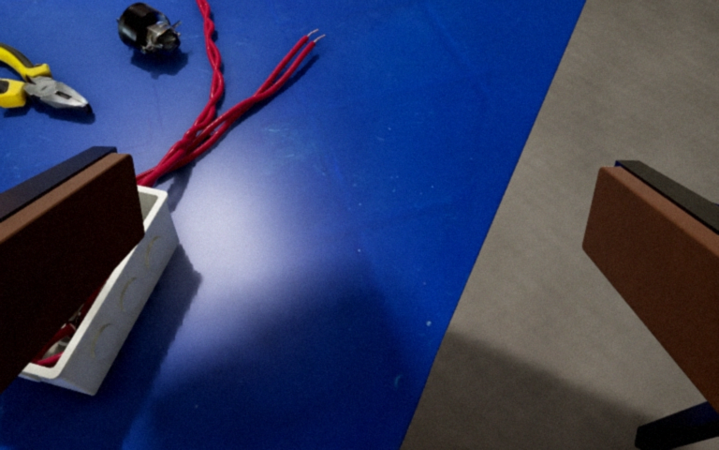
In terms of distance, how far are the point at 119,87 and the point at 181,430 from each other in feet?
0.92

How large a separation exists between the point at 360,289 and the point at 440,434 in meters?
0.77

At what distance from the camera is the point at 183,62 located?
0.43 m

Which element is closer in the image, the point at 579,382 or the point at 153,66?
the point at 153,66

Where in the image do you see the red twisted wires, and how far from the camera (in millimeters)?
(176, 160), 348 millimeters

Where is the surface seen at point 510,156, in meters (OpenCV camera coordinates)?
(0.110, -0.050, 0.373)

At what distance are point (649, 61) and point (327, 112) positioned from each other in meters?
1.61

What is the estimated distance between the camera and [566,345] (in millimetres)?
1081

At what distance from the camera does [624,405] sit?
1011 millimetres

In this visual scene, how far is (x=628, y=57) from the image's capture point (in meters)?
1.64

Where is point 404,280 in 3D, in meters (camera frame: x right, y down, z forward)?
(0.028, 0.034, 0.313)

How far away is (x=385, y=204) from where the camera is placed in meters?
0.35

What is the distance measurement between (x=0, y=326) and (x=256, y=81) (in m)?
0.39

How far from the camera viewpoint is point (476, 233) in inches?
13.13

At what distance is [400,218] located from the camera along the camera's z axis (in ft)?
1.11

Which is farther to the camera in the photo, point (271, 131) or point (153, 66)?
point (153, 66)

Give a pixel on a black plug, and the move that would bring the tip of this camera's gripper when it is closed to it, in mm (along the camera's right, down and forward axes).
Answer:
(156, 28), offset (-163, -153, 326)

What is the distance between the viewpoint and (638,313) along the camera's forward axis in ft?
0.23

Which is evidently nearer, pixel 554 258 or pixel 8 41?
pixel 8 41
